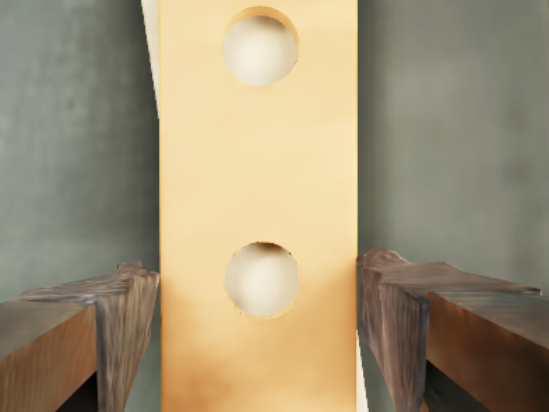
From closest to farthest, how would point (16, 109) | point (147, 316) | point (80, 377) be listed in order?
1. point (80, 377)
2. point (147, 316)
3. point (16, 109)

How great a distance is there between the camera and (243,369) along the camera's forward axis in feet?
0.385

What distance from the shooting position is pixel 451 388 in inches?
3.88

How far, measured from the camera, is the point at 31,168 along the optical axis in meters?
0.135

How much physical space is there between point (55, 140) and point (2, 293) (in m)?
0.029

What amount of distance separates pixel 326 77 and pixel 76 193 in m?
0.050

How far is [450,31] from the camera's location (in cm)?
13.8

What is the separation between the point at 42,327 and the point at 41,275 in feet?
0.203

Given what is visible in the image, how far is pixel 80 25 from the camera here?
136 mm

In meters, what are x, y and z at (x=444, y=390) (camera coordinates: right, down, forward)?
(0.022, 0.024, 0.098)

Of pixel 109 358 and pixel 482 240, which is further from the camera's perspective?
pixel 482 240

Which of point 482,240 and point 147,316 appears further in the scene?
point 482,240

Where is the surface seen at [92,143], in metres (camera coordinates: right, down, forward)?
(-0.033, -0.011, 0.136)

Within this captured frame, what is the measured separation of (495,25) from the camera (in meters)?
0.138

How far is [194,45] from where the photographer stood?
11.8 cm

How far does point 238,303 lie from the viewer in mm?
125

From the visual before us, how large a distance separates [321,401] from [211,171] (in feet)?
0.131
